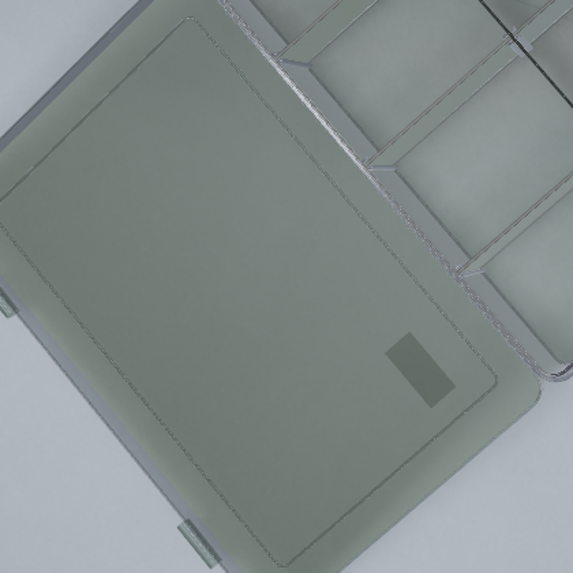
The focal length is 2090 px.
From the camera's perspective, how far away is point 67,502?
2.523 ft

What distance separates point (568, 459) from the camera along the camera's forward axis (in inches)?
28.68

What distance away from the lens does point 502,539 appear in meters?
0.734

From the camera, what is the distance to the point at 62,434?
2.525 ft

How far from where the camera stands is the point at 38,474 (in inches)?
30.37

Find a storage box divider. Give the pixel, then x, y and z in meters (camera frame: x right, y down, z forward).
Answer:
(539, 210), at (0.087, -0.026, 0.714)

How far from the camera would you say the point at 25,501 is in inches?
30.42

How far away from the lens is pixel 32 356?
0.772 metres

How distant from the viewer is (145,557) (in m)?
0.763
